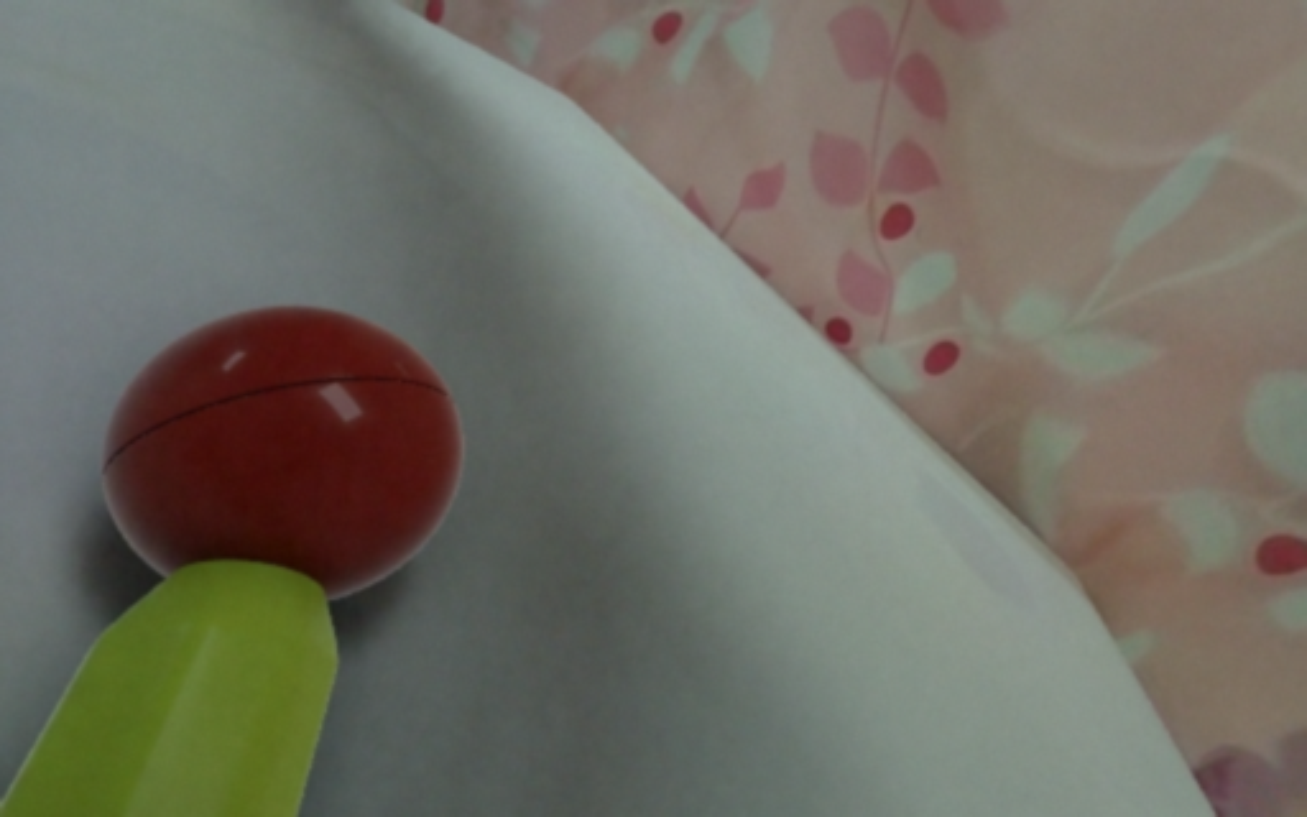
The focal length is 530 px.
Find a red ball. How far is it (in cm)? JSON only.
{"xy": [284, 468], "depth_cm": 4.8}
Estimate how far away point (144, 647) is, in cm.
4.0
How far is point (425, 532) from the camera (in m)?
0.061
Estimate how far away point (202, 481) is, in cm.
4.6
